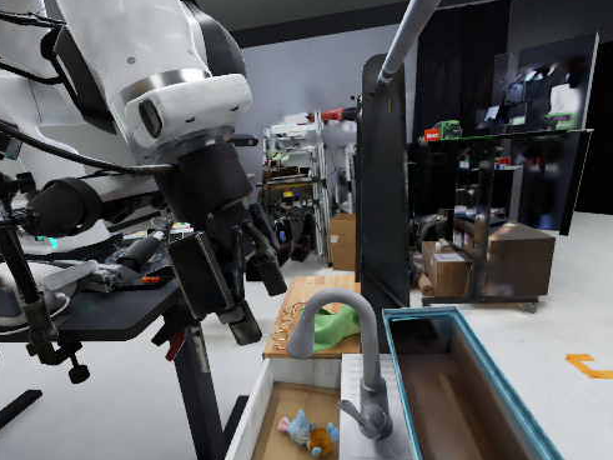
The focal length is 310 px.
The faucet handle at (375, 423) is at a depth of 38 centimetres.
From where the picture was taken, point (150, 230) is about 81 centimetres away.
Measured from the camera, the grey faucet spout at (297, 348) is 40 centimetres away.
